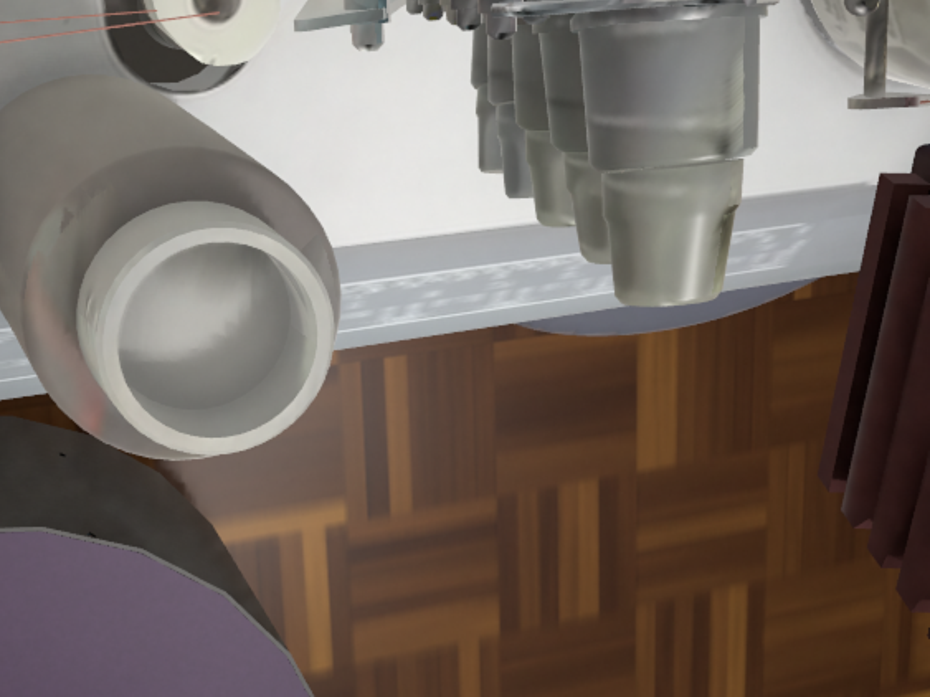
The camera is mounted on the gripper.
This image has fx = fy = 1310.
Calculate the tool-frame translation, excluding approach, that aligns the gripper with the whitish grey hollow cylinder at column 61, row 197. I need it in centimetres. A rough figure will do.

Go 5 centimetres to the left and 5 centimetres down.

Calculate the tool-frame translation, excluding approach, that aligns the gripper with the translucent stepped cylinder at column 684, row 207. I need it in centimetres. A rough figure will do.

To line the gripper up with the translucent stepped cylinder at column 684, row 207 in its own frame, it should move 5 centimetres to the right and 2 centimetres down.

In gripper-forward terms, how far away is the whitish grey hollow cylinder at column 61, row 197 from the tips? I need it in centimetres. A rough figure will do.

It's 16 centimetres.

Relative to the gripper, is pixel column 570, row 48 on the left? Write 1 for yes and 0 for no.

0

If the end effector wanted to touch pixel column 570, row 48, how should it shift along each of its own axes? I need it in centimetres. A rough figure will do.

The TCP reaches pixel column 570, row 48 after a tool-frame translation of 4 centimetres to the right, 1 centimetre down and 12 centimetres forward.

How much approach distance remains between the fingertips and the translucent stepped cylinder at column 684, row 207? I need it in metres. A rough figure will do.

The translucent stepped cylinder at column 684, row 207 is 0.08 metres ahead.

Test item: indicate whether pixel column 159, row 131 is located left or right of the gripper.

Pixel column 159, row 131? left.

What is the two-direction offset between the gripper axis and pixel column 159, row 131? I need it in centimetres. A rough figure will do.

The in-plane displacement from the gripper axis to pixel column 159, row 131 amounts to 3 centimetres to the left and 4 centimetres down.

